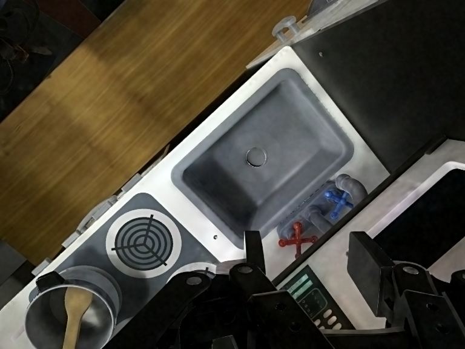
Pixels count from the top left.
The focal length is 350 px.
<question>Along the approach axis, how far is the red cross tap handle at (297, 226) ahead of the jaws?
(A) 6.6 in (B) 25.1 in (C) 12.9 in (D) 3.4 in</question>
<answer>C</answer>
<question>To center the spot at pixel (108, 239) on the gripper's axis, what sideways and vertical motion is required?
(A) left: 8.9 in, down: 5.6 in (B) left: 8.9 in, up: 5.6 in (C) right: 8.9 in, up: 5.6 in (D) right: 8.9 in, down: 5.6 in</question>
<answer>A</answer>
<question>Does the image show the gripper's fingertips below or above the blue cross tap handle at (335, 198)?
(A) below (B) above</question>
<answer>A</answer>
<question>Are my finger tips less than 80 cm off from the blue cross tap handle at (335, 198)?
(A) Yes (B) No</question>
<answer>A</answer>
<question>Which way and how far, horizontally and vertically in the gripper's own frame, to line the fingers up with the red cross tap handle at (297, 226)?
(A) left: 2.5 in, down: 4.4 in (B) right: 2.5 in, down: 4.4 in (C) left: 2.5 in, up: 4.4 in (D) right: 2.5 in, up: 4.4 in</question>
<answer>B</answer>
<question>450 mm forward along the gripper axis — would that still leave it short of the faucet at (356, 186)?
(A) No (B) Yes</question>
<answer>A</answer>
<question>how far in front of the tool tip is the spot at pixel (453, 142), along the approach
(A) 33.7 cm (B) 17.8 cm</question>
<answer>B</answer>
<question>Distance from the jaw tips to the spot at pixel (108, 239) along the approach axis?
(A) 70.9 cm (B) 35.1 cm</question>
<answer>B</answer>
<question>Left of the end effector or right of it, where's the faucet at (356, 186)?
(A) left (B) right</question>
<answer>B</answer>
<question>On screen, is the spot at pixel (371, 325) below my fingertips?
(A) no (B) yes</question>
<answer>B</answer>
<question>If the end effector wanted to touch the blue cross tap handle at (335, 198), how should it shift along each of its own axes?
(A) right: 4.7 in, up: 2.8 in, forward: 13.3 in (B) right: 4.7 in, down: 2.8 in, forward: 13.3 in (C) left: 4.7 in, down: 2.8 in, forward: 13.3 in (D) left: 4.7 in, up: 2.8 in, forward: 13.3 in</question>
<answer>B</answer>
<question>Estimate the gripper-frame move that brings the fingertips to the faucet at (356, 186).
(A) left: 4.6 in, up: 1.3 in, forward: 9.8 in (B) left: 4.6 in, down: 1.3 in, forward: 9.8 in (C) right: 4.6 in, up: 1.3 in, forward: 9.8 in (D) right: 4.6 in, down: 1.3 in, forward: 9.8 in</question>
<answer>D</answer>
